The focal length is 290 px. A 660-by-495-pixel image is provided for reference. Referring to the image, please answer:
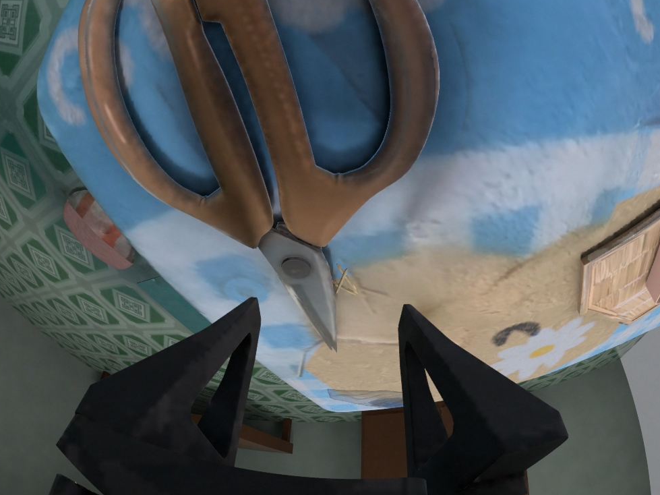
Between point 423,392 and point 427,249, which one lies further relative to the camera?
point 427,249

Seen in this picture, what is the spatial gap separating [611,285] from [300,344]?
245mm

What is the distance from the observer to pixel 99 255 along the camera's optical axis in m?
0.940

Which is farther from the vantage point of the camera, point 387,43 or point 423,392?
point 423,392

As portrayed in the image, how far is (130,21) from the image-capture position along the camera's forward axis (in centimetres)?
6.2

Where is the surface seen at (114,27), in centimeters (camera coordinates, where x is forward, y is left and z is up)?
(6.0, 7.3, 7.6)

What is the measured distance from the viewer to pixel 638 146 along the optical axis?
7.9 centimetres

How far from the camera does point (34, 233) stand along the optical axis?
0.919 metres

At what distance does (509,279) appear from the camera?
15.0cm

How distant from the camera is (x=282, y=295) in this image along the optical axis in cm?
16.5

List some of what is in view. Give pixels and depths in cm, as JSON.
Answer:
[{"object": "orange-handled scissors", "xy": [253, 27], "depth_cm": 6.2}, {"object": "clear flat sheet", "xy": [354, 396], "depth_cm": 28.0}]

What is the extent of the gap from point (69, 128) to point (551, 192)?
224 millimetres

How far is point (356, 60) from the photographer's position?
0.078 metres

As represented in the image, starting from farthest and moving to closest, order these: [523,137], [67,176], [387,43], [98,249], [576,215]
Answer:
[98,249]
[67,176]
[576,215]
[523,137]
[387,43]

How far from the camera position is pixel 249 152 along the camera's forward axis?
0.305ft

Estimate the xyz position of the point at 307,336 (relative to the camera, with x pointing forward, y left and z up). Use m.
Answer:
(0.201, 0.016, -0.064)

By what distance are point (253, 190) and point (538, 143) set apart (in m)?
0.113

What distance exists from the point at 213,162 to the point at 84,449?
0.299 feet
